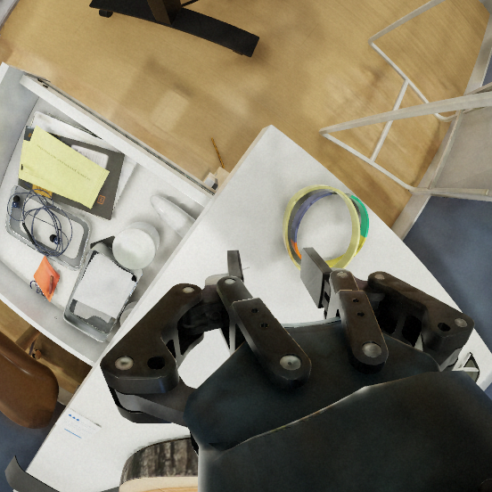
Find the depth of the dark grey folder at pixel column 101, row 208. Measure in cm. A rough figure will do. Tell me briefly.

Looks like 34 centimeters.

Find the depth of the multicoloured wristband at pixel column 311, row 201. Measure in cm. A rough figure will do. Tell me briefly.

Looks like 20 centimeters.

Find the depth of the yellow sachet. Measure in cm. A rough figure will do. Tell me briefly.

Looks like 32 centimeters.

Find the depth of the white pot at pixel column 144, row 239. Measure in cm. A rough figure will do. Tell me briefly.

Looks like 32 centimeters.

Find the depth of the flat yellow paper at pixel column 51, row 151. Measure in cm. A rough figure will do. Tell me briefly.

Looks like 31 centimeters.

